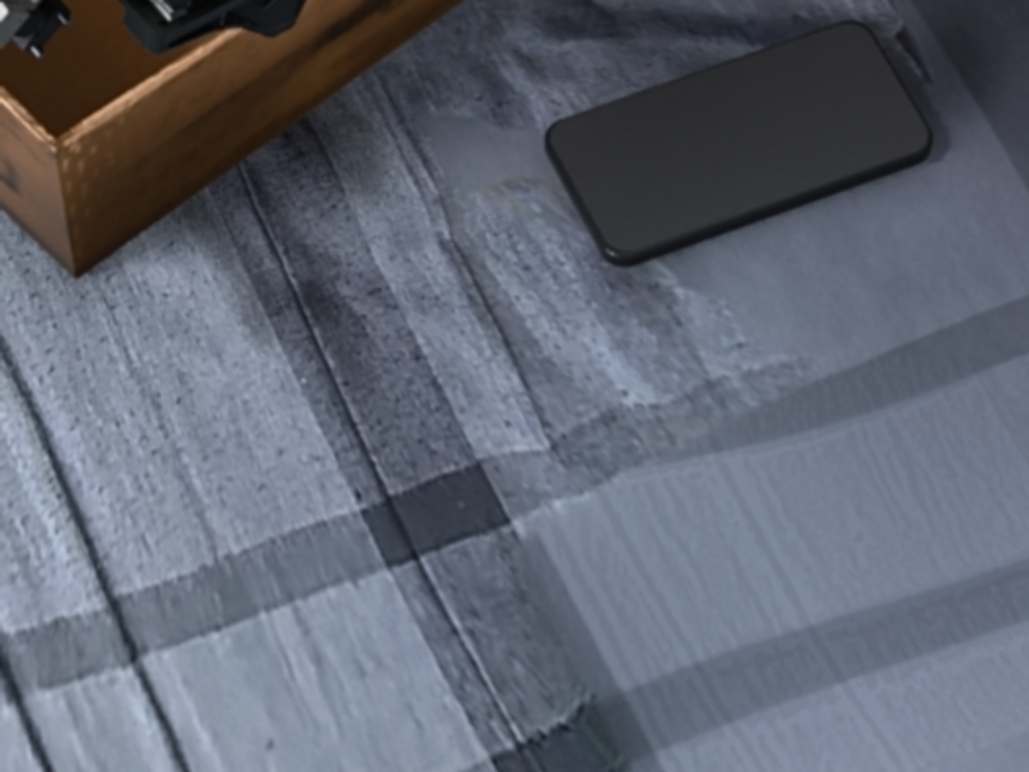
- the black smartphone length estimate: 0.16 meters
